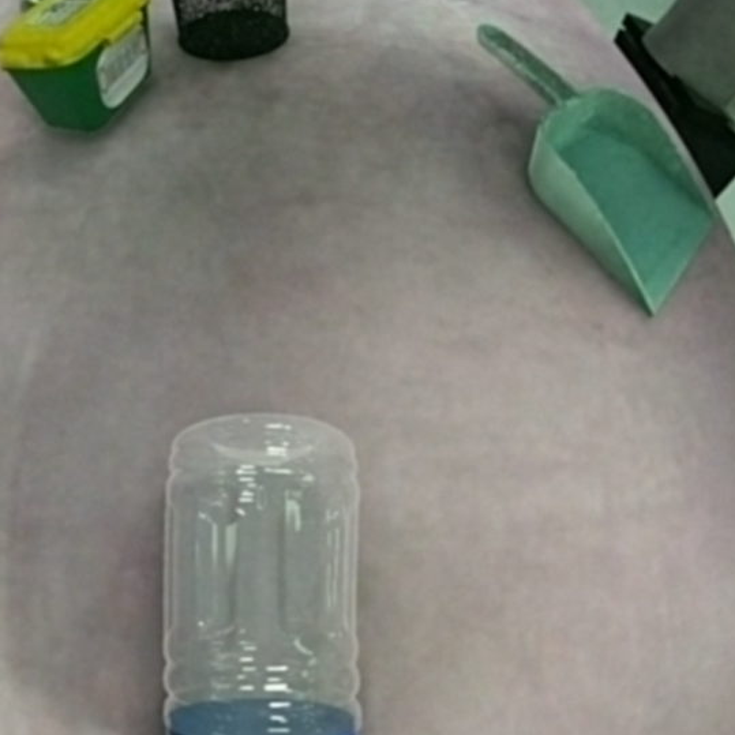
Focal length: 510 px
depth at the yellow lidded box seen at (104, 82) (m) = 0.24
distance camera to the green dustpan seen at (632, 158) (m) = 0.32
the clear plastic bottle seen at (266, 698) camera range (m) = 0.11
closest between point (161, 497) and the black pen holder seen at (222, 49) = point (161, 497)
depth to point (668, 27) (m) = 0.38
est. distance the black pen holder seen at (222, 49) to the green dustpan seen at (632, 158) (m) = 0.30
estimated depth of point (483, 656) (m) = 0.18
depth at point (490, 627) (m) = 0.19
